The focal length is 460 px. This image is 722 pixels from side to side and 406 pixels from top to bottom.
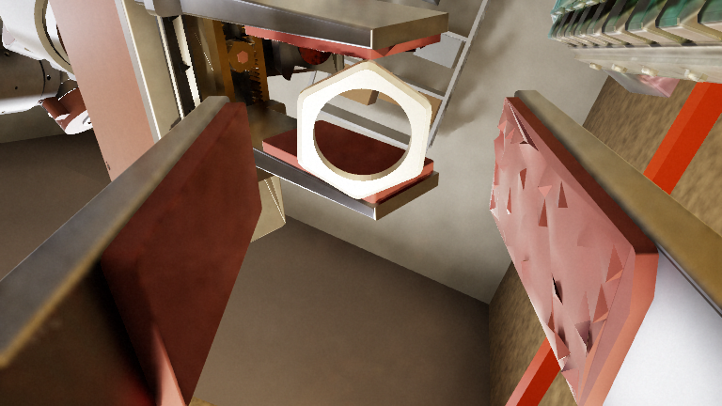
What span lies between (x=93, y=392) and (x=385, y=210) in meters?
0.07

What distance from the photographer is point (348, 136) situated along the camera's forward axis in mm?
123

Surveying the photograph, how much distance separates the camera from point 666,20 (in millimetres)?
293

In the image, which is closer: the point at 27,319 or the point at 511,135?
the point at 27,319

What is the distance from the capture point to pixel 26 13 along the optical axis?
0.20 metres

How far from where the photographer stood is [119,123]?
17.4cm

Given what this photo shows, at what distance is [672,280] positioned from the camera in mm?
36

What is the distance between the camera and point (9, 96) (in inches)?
21.64

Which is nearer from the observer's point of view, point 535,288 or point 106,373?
point 106,373

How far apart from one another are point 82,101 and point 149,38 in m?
0.61

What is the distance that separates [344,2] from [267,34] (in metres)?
0.02

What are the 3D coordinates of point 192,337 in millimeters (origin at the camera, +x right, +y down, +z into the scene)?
(-19, 15, 51)

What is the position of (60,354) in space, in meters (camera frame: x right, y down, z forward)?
(-0.023, 0.011, 0.034)

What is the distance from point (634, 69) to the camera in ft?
1.55

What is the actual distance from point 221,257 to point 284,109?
0.353ft

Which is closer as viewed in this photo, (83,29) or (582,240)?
(582,240)

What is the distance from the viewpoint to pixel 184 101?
145mm
